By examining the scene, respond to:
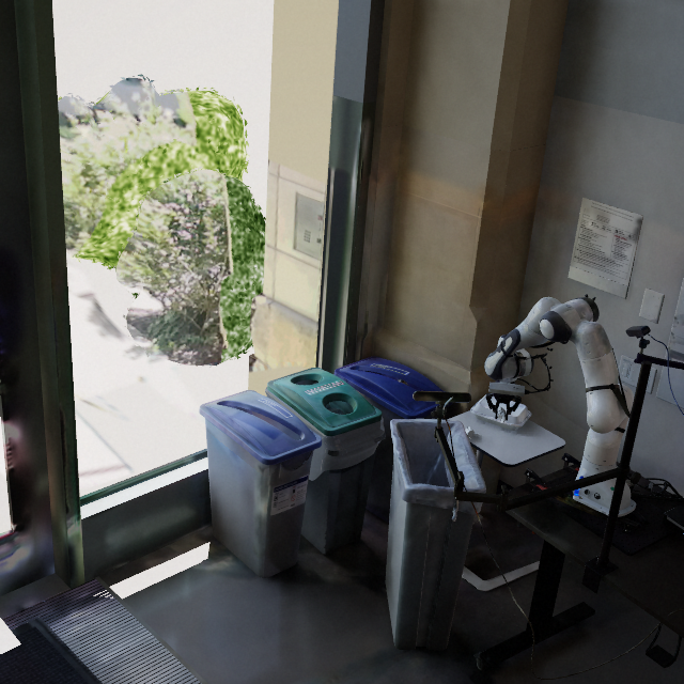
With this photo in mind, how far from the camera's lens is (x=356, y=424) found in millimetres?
3887

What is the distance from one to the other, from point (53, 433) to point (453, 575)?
1.574 metres

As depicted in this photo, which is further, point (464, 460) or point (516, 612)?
point (516, 612)

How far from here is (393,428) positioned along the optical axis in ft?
12.012

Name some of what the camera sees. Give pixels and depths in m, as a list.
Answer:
- blue slotted lid (277, 449): 3.694 m
- black desk (635, 546): 3.097 m
- blue lidded bin (253, 513): 3.859 m
- grey open bin (419, 540): 3.413 m
- green lid (322, 418): 3.875 m

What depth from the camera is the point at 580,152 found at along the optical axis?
151.18 inches

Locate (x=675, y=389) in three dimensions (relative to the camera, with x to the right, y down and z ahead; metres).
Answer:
(1.322, 0.188, 3.781)

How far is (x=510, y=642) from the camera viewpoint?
142.56 inches

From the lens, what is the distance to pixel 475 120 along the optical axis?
3.815 m

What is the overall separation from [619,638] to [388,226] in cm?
197.8

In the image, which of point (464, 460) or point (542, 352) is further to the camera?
point (542, 352)

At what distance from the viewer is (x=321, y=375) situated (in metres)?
4.181

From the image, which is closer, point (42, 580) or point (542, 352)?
point (42, 580)

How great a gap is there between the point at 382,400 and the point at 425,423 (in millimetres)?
457

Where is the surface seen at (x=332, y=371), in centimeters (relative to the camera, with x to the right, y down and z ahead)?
(-4.3, 14.0, 453.7)

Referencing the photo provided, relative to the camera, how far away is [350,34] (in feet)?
12.860

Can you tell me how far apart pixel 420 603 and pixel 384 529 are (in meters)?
0.802

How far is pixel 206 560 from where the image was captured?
4054 millimetres
